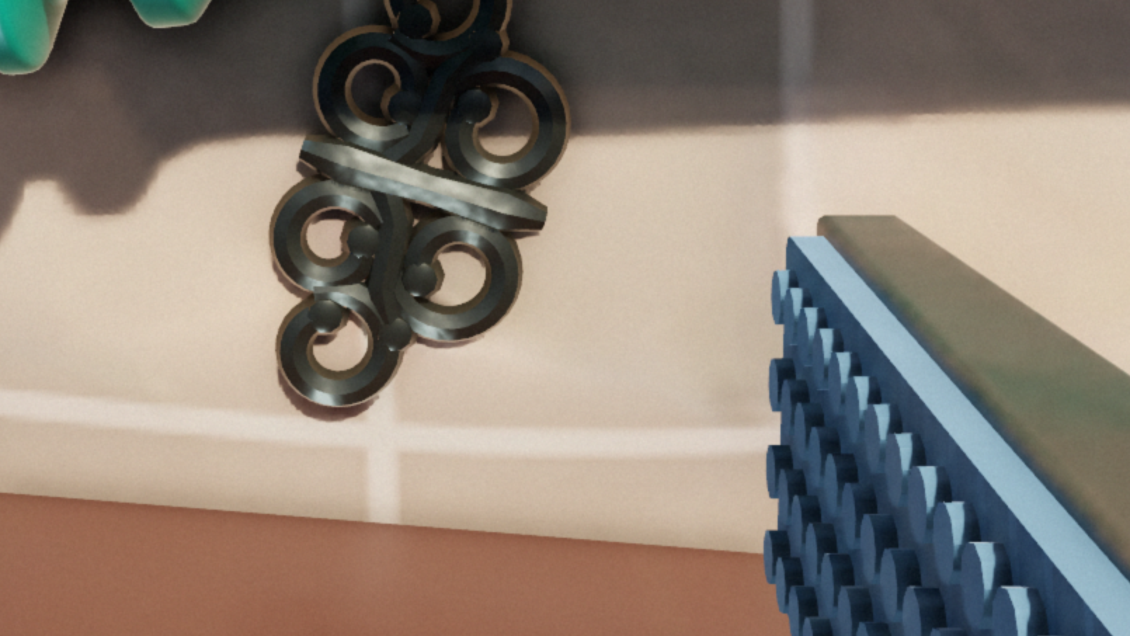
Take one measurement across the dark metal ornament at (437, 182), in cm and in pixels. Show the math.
Actual size ≈ 2.3 cm
Opposite edges: (303, 142), (547, 215)
Size in the image = √((547 - 303)² + (215 - 142)²) = 255 px
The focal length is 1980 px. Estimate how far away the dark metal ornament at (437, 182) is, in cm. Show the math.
Distance = focal length × actual size / size in the image = 1980 × 2.3 / 255 = 17.9 cm
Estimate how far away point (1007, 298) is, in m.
0.10
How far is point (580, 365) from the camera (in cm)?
18.4
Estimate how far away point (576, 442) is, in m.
0.19
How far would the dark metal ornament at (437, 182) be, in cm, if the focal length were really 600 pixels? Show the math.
Distance = focal length × actual size / size in the image = 600 × 2.3 / 255 = 5.4 cm
